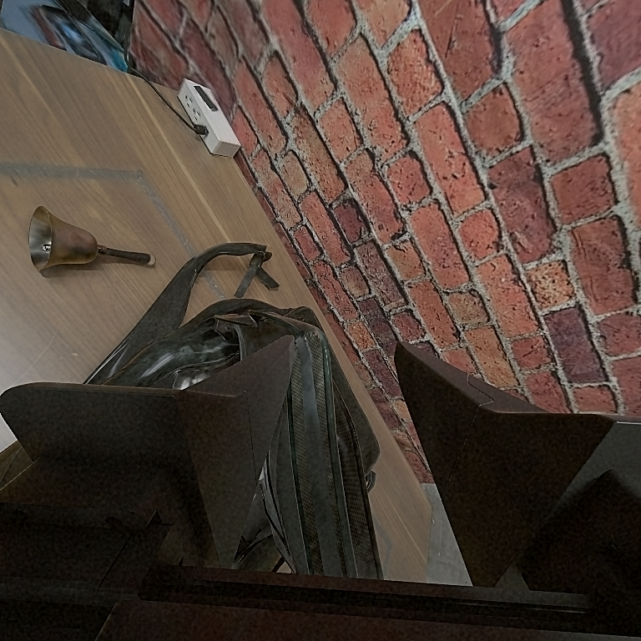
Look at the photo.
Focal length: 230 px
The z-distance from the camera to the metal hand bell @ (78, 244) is 0.29 m.
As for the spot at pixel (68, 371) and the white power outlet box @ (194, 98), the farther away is the white power outlet box @ (194, 98).
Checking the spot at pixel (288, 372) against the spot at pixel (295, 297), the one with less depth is the spot at pixel (288, 372).
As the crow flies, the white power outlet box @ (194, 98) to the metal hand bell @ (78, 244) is 0.46 m.
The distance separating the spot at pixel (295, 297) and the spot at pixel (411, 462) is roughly 0.73 m.
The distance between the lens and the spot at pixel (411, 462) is 0.83 m.
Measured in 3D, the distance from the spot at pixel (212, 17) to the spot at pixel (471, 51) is 0.53 m.
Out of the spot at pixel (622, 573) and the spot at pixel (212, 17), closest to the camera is the spot at pixel (622, 573).
